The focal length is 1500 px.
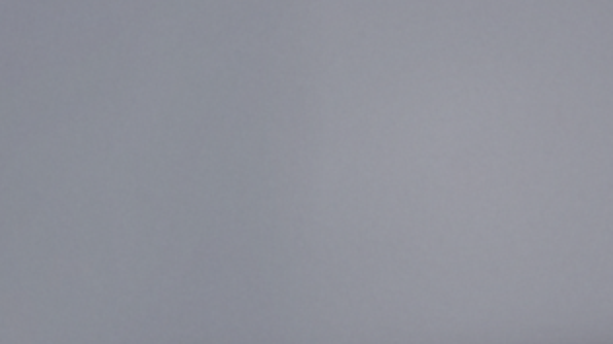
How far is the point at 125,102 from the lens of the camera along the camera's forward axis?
9.3cm

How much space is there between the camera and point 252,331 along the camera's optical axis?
80mm

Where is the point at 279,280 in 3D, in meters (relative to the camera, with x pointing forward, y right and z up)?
(0.082, -0.001, -0.006)

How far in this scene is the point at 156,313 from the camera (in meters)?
0.08

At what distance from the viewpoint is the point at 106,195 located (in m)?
0.09

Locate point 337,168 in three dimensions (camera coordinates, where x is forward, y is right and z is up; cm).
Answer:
(8.7, 0.2, 0.0)

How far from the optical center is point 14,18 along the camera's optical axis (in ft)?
0.33

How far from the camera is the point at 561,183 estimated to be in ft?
0.27

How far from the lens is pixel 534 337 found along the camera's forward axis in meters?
0.08

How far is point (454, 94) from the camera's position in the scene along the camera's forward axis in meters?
0.09

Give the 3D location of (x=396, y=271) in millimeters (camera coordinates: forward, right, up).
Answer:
(81, 5, -5)

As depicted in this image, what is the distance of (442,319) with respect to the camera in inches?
3.10
